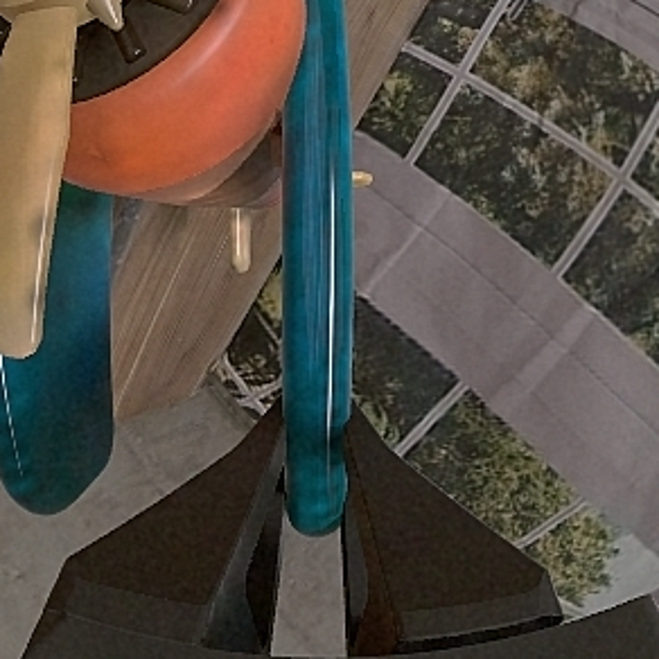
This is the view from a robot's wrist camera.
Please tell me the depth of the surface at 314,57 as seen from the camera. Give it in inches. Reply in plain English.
Along the camera's viewing axis, the surface at 314,57 is 2.9 in out.
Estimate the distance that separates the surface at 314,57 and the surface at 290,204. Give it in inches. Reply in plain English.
The distance of the surface at 314,57 from the surface at 290,204 is about 1.2 in.
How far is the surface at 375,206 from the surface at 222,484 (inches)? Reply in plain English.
In the real scene, the surface at 375,206 and the surface at 222,484 are separated by 17.7 in, point to point.
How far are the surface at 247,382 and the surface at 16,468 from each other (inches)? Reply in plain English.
As the crow flies, the surface at 247,382 to the surface at 16,468 is 21.0 in.
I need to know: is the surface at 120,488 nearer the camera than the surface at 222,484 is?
Nope.
